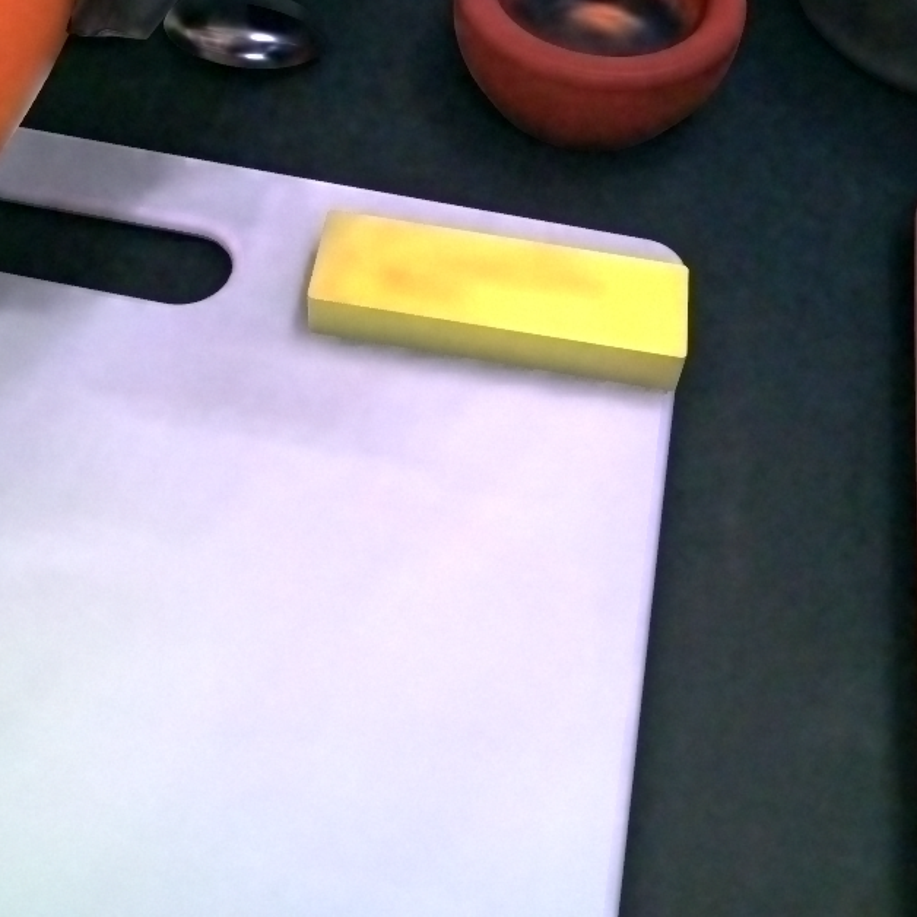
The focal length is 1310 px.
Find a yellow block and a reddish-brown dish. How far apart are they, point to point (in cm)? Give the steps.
Yellow block: at (546, 319), depth ≈ 26.0 cm
Reddish-brown dish: at (643, 22), depth ≈ 32.6 cm
Offset in the image plane ≈ 8.1 cm
Depth offset = 32.6 - 26.0 = 6.6 cm
Straight-line distance = sqrt(offset in the image plane^2 + depth offset^2) = sqrt(8.1^2 + 6.6^2) = 10.4 cm
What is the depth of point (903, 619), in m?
0.24
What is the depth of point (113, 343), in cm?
26.6
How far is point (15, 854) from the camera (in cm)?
20.4
